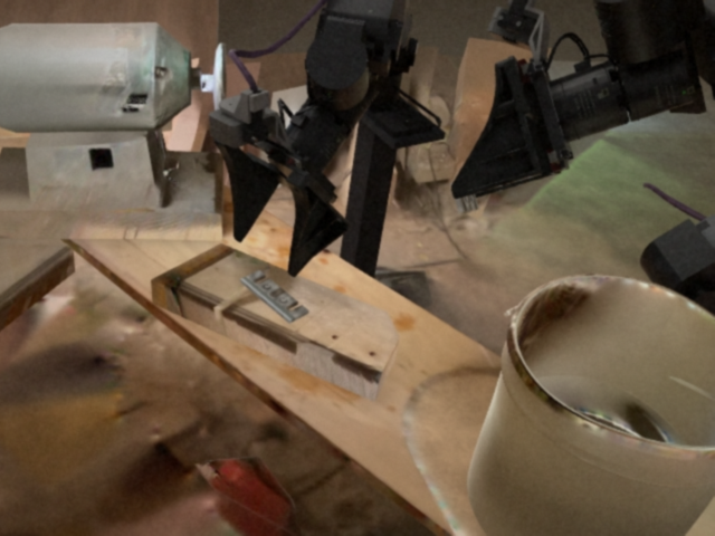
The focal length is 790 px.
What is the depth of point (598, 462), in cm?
55.2
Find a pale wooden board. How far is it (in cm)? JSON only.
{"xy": [342, 336], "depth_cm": 82.2}
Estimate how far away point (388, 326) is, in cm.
83.8
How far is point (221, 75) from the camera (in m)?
0.887
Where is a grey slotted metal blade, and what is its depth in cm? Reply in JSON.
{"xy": [276, 295], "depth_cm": 85.8}
